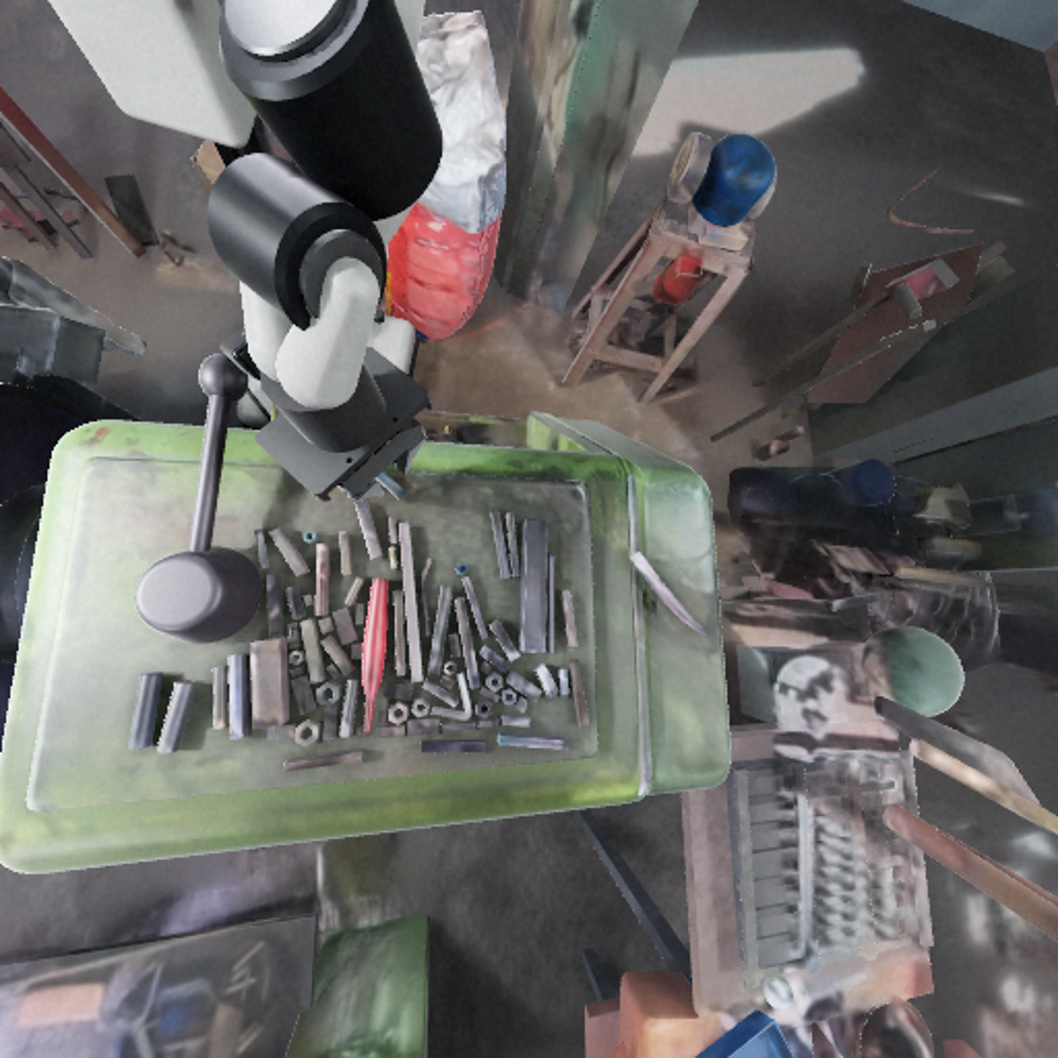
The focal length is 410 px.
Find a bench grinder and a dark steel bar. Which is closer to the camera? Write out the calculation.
Bench grinder: pixel (732, 201), depth ≈ 99.2 cm
Dark steel bar: pixel (534, 575), depth ≈ 39.2 cm
Comparison: 39.2 < 99.2
Closer: dark steel bar
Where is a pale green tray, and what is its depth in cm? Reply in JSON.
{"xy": [263, 813], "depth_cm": 34.6}
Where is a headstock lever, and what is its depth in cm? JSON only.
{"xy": [205, 610], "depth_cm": 30.7}
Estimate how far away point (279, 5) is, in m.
0.134
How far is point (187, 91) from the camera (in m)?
0.548
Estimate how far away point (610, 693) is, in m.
0.423
